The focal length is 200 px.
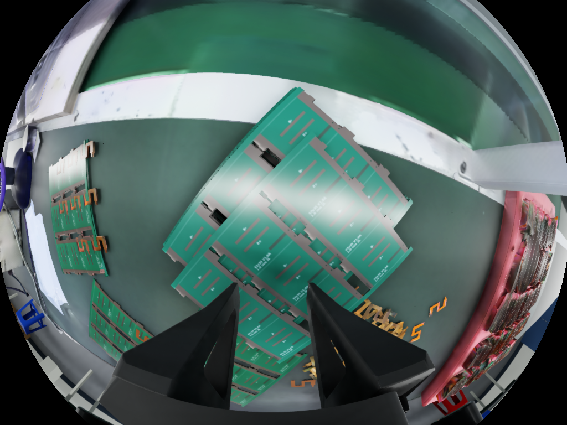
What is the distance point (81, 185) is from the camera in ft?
0.441

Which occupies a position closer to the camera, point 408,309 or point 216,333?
point 216,333

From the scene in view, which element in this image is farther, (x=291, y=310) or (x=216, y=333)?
(x=291, y=310)

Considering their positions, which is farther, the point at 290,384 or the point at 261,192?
the point at 290,384

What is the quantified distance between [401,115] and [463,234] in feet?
0.486

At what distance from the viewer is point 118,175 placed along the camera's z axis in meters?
0.138

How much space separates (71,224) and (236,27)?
11.08 inches

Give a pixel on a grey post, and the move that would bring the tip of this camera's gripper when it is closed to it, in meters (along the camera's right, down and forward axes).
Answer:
(485,171), offset (0.212, -0.086, 0.017)

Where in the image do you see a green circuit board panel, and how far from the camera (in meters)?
[73,168], 0.128 meters

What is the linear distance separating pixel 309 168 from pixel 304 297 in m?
0.088

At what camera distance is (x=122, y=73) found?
0.418 ft

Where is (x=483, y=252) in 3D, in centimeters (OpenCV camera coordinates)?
(26.2, 5.3, 16.1)

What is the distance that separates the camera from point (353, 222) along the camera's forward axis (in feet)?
0.407

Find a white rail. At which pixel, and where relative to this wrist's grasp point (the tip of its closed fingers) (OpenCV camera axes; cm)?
(379, 120), offset (8.4, -12.0, 3.1)

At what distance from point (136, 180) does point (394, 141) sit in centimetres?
22.3

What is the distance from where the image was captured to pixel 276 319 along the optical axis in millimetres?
133

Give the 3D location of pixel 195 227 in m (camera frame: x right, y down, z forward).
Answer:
(-0.059, 0.010, 0.123)

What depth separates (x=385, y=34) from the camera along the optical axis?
132 mm

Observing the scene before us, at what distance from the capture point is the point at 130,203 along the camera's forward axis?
0.465ft

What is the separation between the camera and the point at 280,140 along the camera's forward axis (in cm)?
11.7
